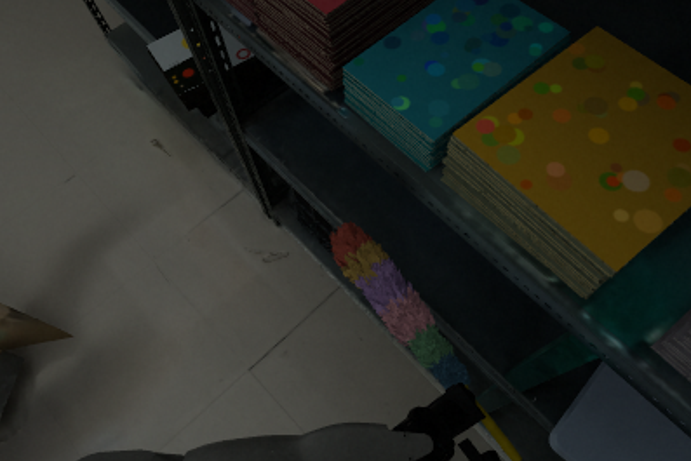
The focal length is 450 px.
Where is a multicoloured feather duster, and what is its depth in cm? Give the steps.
Position in the image: (362, 265)
Edge pixels: (384, 321), (419, 294)
Span in pixels = sqrt((419 - 384)^2 + (321 - 294)^2) = 44 px
Physical span: about 8.5 cm
Distance = focal length * physical span / span in pixels = 450 * 8.5 / 44 = 86.9 cm
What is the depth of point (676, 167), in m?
0.555
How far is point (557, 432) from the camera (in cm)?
90.3
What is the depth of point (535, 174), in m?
0.567
